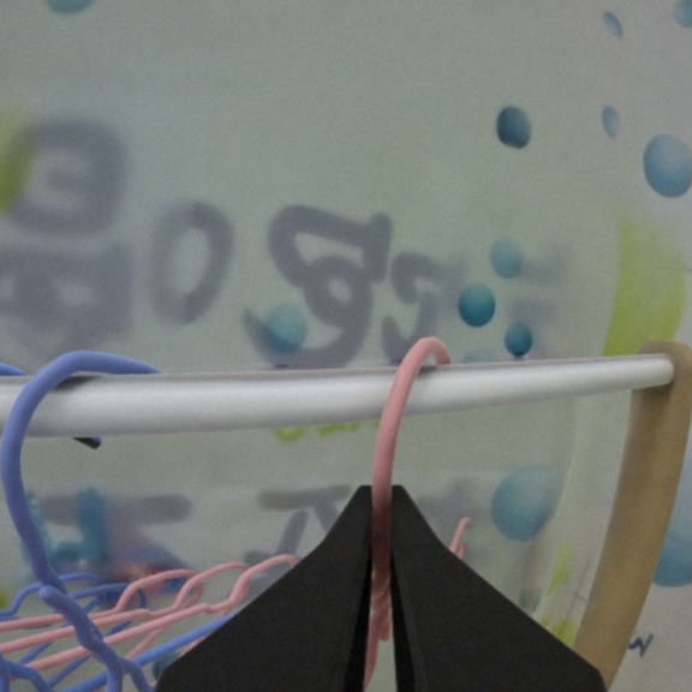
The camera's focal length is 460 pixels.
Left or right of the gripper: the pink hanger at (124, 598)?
left
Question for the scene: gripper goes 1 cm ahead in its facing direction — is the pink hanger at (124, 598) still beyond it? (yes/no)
Yes
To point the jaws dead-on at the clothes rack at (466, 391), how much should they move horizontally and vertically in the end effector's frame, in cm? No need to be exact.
right by 2, then up by 3
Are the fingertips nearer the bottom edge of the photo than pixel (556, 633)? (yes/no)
No
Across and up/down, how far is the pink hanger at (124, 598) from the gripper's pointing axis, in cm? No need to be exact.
left by 12, then down by 11
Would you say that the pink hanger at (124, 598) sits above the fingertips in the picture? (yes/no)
No
